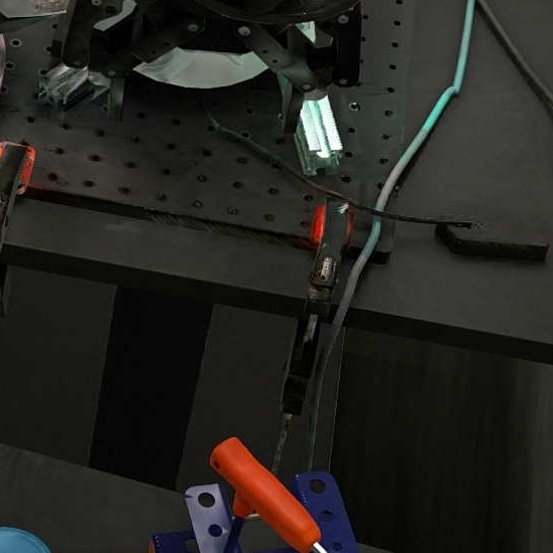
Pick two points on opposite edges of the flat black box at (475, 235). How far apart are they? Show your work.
Real size ≈ 8.1 cm
Endpoints: (434, 232), (549, 243)
Size in pixels = √((549 − 434)² + (243 − 232)²) = 116 px
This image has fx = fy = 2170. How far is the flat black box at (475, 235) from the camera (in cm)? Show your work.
Distance = focal length × real size / size in pixels = 2170 × 8.1 / 116 = 151.5 cm
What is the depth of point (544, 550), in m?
2.589
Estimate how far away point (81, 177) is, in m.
1.513
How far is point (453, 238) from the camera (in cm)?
152.3
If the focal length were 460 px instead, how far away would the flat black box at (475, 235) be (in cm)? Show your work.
Distance = focal length × real size / size in pixels = 460 × 8.1 / 116 = 32.1 cm
